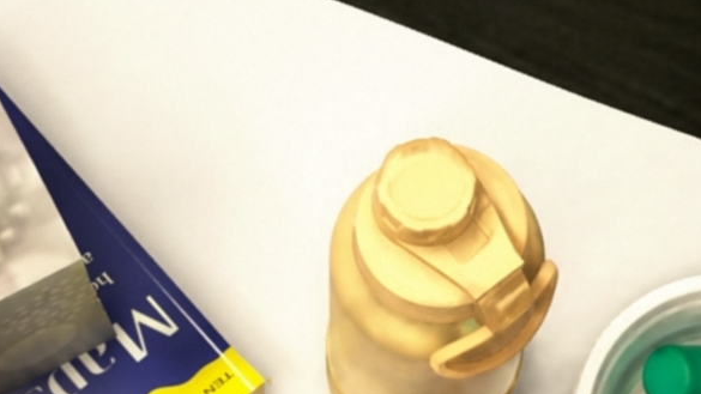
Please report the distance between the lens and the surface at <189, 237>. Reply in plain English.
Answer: Looks like 1182 mm.
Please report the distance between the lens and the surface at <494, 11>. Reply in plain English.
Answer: Looks like 2062 mm.
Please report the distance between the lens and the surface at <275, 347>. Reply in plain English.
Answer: Looks like 1165 mm.
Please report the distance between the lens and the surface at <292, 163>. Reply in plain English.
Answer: Looks like 1195 mm.
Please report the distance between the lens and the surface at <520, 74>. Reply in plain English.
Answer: Looks like 1211 mm.
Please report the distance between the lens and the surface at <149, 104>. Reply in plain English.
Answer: Looks like 1204 mm.
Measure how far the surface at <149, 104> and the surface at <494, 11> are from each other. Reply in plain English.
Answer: My estimate is 895 mm.
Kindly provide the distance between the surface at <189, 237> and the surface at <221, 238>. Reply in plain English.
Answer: It comes to 16 mm.
